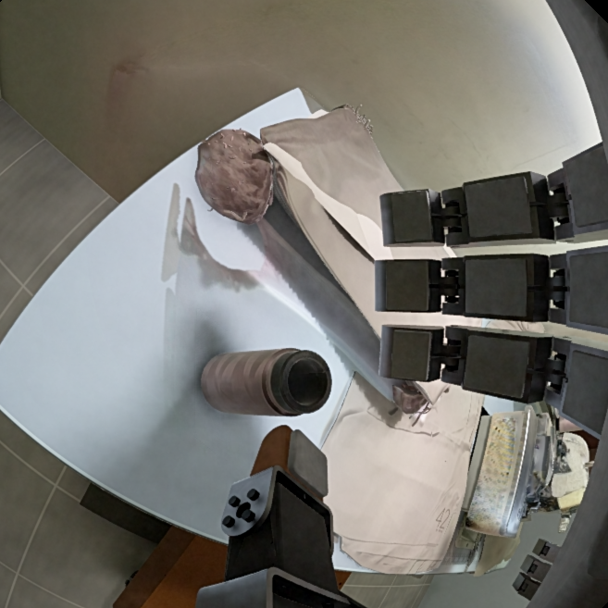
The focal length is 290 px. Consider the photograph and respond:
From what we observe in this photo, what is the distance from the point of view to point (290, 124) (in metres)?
0.240

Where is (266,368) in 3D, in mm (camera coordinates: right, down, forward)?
(-18, 30, 134)

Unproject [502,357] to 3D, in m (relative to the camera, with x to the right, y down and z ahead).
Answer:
(0.092, 0.024, 0.114)

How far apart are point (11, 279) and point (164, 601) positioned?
1.028 metres

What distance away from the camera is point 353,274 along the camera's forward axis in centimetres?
26.1

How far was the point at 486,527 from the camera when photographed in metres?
0.294

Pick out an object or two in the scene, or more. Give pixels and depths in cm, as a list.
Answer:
- beige fabric panel (370, 241): 27.0 cm
- thin pink thread cone (235, 385): 15.3 cm

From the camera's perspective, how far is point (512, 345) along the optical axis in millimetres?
110

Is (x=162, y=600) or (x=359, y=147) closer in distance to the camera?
(x=359, y=147)

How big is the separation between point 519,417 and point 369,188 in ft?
1.438

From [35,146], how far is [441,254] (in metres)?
1.389

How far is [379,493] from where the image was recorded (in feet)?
0.881

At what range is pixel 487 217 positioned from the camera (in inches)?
4.58

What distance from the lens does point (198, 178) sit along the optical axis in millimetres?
236

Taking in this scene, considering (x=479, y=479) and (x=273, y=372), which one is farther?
(x=479, y=479)

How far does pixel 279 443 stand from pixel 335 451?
6.87 inches

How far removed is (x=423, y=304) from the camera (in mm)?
145

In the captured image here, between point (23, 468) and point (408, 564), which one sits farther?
point (23, 468)
